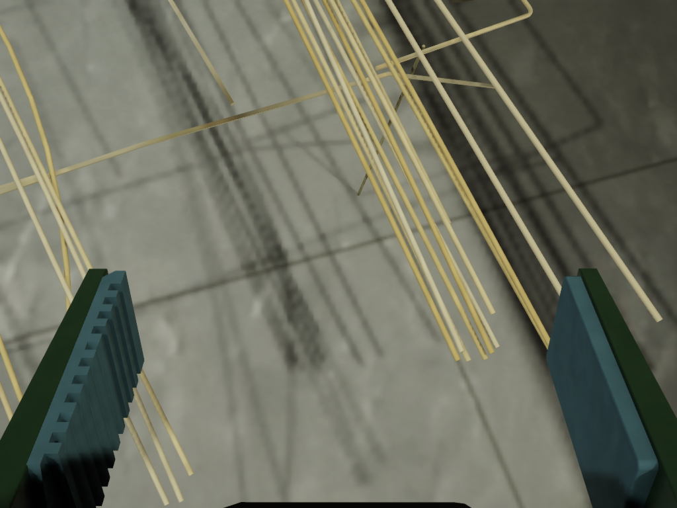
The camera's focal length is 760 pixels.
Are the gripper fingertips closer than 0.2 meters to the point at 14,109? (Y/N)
N
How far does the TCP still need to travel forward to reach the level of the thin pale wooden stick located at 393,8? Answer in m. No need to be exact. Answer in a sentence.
The approach depth from the fingertips to the thin pale wooden stick located at 393,8 is about 0.32 meters.
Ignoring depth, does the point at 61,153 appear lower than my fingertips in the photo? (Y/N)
N.
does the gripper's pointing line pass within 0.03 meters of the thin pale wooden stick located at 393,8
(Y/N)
N
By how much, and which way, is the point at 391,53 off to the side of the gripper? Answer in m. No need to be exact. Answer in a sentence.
Measured sideways from the fingers, the position of the point at 391,53 is 0.03 meters right.
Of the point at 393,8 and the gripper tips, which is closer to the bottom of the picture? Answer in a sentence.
The gripper tips are closer to the bottom edge than the point at 393,8.
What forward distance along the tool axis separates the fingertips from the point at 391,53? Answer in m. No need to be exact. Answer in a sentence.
To be level with the point at 391,53, the gripper must still advance 0.29 meters.
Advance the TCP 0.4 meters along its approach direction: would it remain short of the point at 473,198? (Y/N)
N
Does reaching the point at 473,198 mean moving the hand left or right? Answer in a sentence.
To grasp the point at 473,198, the jaws have to slide right.
